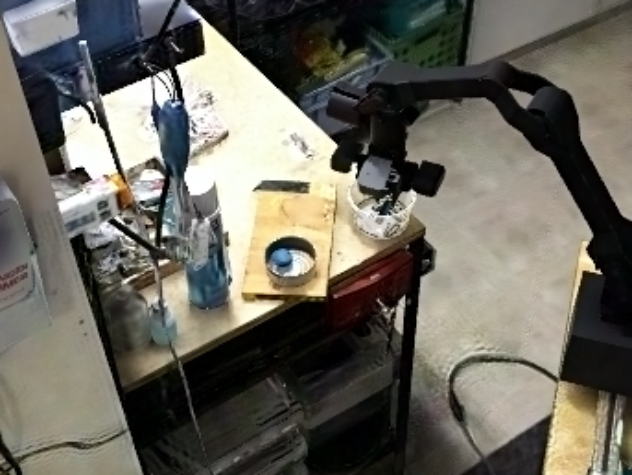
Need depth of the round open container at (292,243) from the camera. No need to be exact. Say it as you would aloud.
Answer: one hundred fifty-eight centimetres
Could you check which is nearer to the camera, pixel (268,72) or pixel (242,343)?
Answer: pixel (242,343)
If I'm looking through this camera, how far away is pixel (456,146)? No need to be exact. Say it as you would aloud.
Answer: three hundred seventeen centimetres
